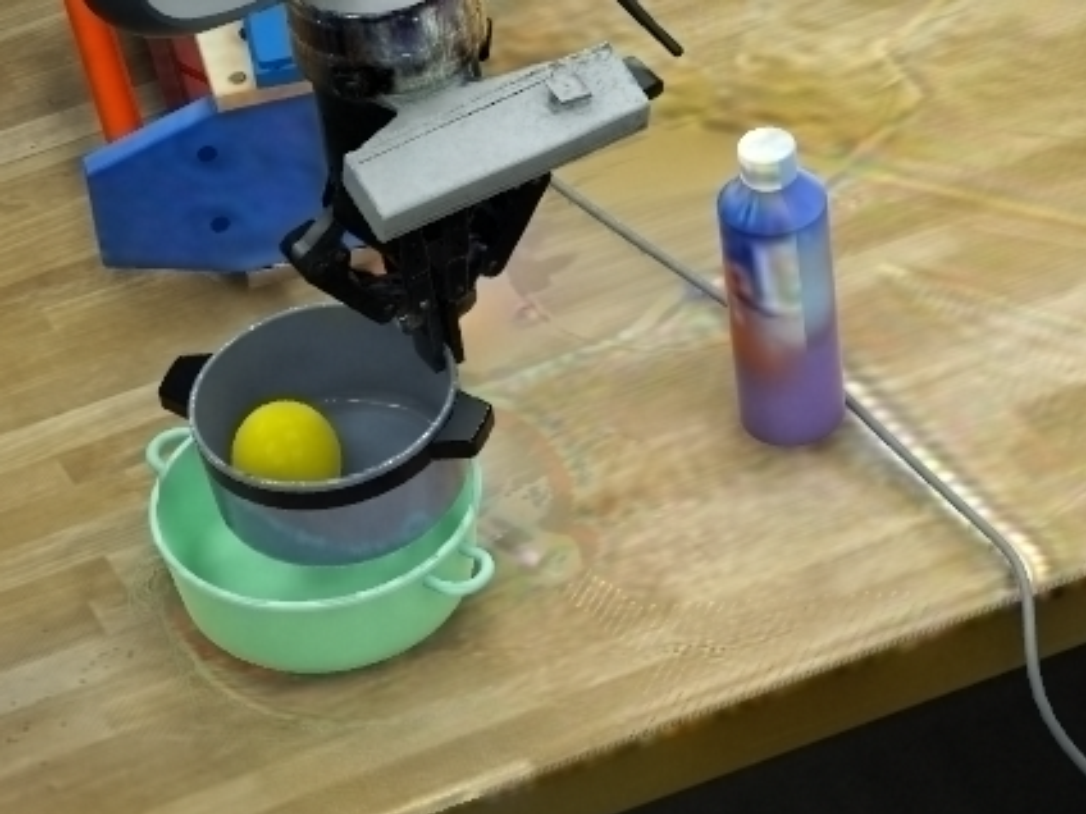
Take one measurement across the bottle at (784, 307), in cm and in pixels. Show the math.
Actual span ~ 5.2 cm
Edges: (727, 313), (837, 302)
Span in the image = sqrt((837 - 727)**2 + (313 - 302)**2) = 111 px
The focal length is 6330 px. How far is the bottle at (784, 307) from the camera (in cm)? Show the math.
Distance from the camera = focal length * actual span / span in the image = 6330 * 5.2 / 111 = 296.5 cm
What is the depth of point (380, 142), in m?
2.72
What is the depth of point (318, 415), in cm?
289.3
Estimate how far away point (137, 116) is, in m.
3.12
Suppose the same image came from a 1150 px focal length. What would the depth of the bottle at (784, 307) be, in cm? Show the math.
Distance from the camera = focal length * actual span / span in the image = 1150 * 5.2 / 111 = 53.9 cm
